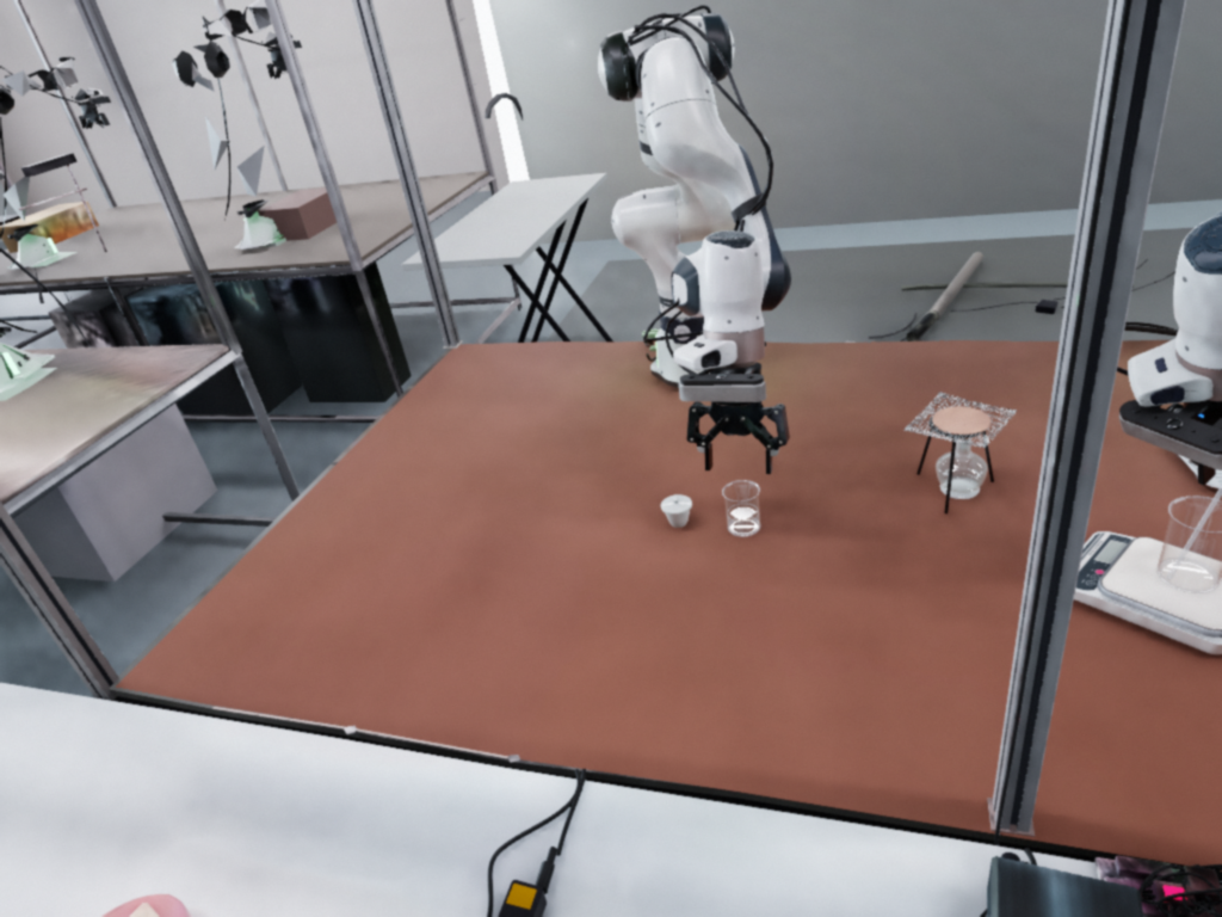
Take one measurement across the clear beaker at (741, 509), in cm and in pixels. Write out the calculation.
Real size ~ 8.9 cm
Opposite edges: (741, 479), (741, 536)
Apparent size = 536 - 479 = 57 px
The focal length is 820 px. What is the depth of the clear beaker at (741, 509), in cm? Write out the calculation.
Depth = focal length * real size / apparent size = 820 * 8.9 / 57 = 128.0 cm
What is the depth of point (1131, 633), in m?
1.024
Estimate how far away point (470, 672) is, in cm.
114.1
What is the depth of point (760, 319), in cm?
117.5
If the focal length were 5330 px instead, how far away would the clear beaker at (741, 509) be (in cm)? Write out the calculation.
Depth = focal length * real size / apparent size = 5330 * 8.9 / 57 = 832.2 cm
